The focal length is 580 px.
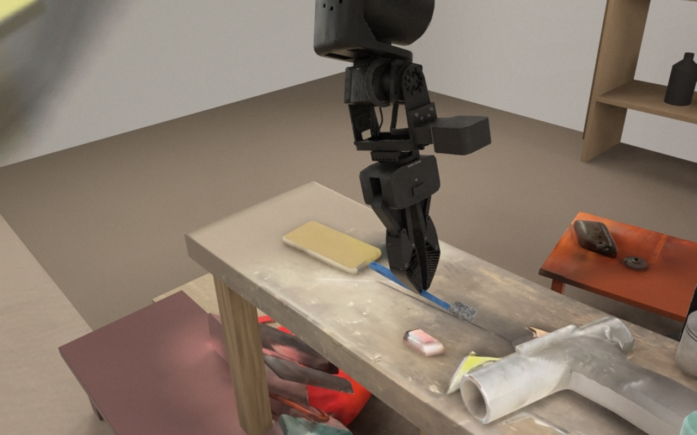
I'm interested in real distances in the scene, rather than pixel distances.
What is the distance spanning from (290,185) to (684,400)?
2.16 meters

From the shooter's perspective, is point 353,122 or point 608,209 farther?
point 608,209

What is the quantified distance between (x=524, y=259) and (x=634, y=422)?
1.51 metres

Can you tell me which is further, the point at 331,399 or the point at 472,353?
the point at 331,399

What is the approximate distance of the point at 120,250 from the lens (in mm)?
2177

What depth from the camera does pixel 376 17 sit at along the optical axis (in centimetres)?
61.2

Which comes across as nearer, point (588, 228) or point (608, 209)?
point (588, 228)

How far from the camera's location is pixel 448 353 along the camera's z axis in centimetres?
69.0

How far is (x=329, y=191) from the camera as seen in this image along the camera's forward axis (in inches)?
42.14

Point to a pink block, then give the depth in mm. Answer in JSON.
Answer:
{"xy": [418, 339], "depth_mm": 692}

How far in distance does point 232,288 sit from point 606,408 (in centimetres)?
53.5

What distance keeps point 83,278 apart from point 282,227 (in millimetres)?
1353

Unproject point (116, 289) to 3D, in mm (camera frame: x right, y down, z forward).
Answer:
(-783, 244, 1961)

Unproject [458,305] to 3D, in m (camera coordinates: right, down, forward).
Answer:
(0.133, 0.107, 0.700)

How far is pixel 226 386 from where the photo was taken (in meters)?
1.29

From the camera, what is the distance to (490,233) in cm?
219.6

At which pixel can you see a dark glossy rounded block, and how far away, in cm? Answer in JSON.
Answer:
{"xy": [597, 240], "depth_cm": 171.7}

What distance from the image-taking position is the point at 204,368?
134.1 centimetres

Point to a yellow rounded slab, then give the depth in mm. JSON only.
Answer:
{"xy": [326, 239], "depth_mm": 904}

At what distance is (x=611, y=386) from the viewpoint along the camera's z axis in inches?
22.83
